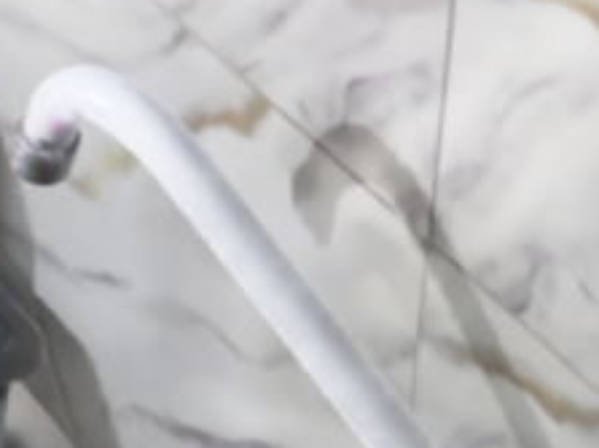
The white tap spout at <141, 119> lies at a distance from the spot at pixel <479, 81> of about 0.113 m.
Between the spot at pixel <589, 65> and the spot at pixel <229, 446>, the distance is 0.354 m.
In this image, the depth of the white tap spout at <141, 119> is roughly 0.767 m.
